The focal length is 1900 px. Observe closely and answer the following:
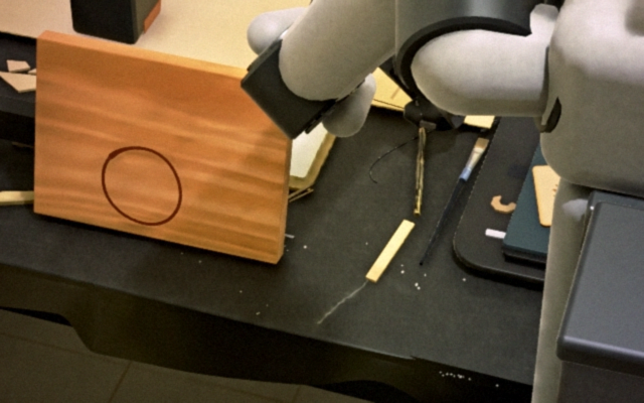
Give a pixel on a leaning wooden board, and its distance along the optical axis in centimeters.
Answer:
[128, 117], 180.0 centimeters

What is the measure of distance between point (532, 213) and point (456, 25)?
2.252 feet

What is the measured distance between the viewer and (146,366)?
8.934 feet

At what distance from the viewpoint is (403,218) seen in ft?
6.180

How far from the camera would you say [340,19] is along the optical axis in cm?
134.9

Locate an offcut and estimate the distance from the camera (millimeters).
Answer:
(24, 86), 2028 millimeters

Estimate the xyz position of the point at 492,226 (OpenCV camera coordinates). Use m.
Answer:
(0.166, 0.024, 1.848)

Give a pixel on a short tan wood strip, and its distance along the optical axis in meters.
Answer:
(378, 266), 1.830 meters

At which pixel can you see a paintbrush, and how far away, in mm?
(483, 144), 1954 mm

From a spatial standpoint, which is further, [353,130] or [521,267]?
[521,267]

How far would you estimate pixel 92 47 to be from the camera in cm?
177.8

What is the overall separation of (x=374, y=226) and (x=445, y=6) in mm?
711

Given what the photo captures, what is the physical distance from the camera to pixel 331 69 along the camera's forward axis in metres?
1.393

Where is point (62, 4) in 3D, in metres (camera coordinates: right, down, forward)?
(-0.288, -0.218, 2.112)

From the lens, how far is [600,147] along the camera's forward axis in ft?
3.906

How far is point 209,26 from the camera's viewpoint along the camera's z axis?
2.082 m

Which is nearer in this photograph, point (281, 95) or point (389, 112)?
point (281, 95)

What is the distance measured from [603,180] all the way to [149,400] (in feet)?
5.099

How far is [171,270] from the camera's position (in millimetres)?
1833

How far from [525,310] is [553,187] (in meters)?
0.139

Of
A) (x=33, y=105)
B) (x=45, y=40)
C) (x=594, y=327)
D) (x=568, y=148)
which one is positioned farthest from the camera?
(x=33, y=105)
